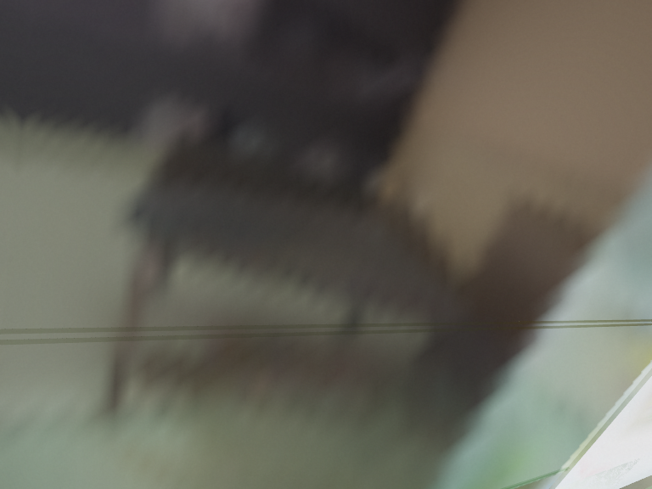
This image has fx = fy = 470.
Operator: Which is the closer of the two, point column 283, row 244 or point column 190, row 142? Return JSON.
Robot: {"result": "point column 190, row 142"}
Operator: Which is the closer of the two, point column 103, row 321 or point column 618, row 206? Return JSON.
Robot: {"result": "point column 103, row 321"}
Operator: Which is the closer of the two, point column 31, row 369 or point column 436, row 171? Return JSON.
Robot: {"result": "point column 31, row 369"}
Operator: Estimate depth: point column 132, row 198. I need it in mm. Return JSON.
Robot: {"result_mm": 180}
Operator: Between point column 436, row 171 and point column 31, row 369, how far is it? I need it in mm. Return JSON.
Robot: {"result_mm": 208}
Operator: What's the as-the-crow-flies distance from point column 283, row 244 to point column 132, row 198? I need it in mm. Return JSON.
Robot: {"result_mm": 72}
